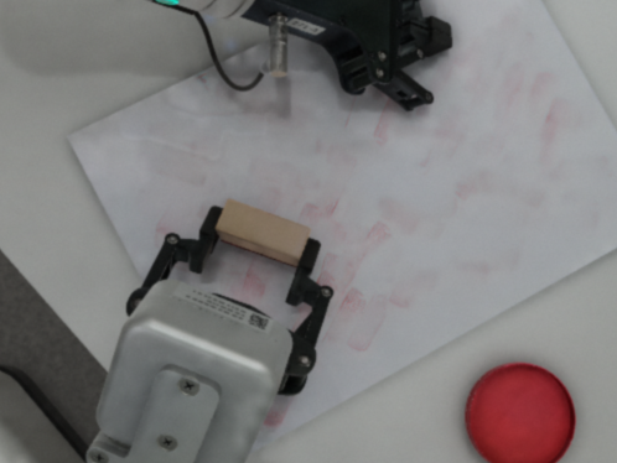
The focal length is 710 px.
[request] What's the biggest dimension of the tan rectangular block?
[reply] 4.5 cm
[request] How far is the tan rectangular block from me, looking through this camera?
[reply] 35.6 cm
